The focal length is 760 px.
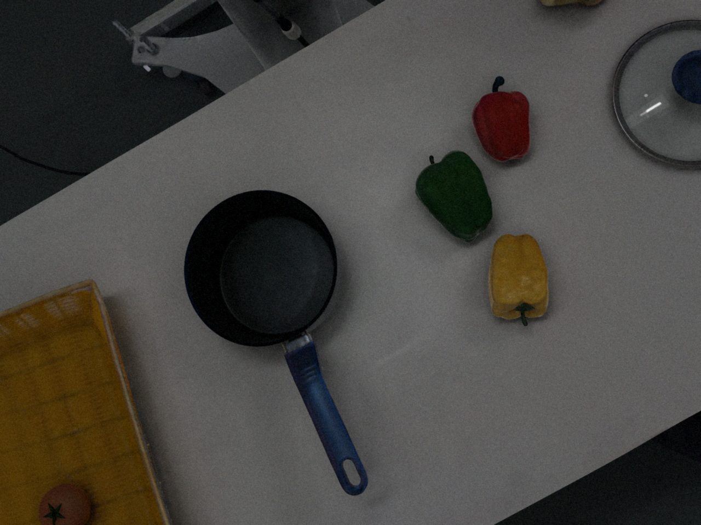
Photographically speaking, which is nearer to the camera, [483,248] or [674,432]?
[483,248]

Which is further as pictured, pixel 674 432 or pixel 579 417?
pixel 674 432

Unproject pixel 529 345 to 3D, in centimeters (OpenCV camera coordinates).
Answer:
(20.2, 9.4, 86.5)

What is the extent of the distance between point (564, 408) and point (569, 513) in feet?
2.628

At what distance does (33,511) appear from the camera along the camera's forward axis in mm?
909

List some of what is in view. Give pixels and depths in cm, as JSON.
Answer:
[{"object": "yellow bell pepper", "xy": [523, 254], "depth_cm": 82.5}, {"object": "black pot", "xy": [277, 245], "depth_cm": 91.5}, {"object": "green bell pepper", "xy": [454, 209], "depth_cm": 83.1}, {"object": "red bell pepper", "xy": [493, 111], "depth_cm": 83.8}]

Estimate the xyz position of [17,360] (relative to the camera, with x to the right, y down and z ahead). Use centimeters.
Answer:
(-40.7, 12.0, 93.4)

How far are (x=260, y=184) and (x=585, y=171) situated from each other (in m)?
0.383

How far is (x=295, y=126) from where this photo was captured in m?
0.933

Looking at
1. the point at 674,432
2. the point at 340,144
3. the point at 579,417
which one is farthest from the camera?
the point at 674,432

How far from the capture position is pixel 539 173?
2.906 feet

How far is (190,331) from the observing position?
0.921 m

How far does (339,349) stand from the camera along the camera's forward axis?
894 mm

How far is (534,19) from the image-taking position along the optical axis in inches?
35.73

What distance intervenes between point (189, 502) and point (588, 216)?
1.868 feet

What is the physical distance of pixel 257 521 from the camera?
0.883 meters

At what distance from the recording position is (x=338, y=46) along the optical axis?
93.7cm

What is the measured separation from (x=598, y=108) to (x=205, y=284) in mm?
499
